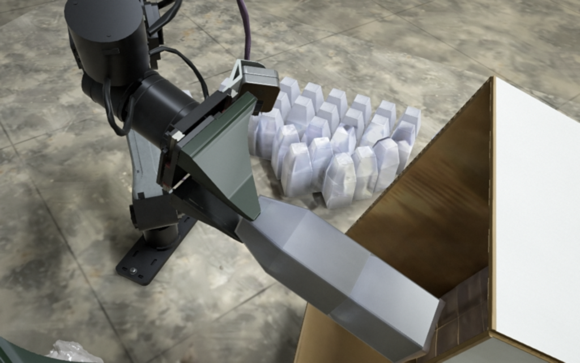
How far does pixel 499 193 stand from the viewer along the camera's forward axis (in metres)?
0.357

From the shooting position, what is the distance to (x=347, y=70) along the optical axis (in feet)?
4.397

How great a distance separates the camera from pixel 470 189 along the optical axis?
557 millimetres

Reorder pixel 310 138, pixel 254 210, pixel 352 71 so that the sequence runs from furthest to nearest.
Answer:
pixel 352 71 → pixel 310 138 → pixel 254 210

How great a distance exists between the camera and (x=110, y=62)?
0.365 meters

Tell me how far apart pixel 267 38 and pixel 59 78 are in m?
0.600

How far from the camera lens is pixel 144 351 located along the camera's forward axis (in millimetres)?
745

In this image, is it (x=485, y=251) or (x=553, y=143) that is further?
(x=485, y=251)

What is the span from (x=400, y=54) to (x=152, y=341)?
1087mm

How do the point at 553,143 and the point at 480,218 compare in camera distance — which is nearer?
the point at 553,143

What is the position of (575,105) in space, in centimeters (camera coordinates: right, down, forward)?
(80.4, -21.5, 130.5)

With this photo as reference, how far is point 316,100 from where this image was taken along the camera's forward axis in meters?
1.065

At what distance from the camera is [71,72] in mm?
1238

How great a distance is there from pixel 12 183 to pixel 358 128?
73.9cm

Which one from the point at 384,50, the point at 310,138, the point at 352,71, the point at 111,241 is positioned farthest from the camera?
the point at 384,50

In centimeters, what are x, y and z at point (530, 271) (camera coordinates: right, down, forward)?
(16.8, 6.3, 32.3)

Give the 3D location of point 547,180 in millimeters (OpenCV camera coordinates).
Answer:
(218, -1, 391)

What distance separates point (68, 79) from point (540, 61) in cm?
139.3

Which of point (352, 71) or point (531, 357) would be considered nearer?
point (531, 357)

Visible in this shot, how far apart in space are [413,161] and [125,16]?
349 millimetres

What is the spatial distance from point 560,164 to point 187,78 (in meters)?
1.026

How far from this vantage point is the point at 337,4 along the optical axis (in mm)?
1619

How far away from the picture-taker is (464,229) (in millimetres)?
607
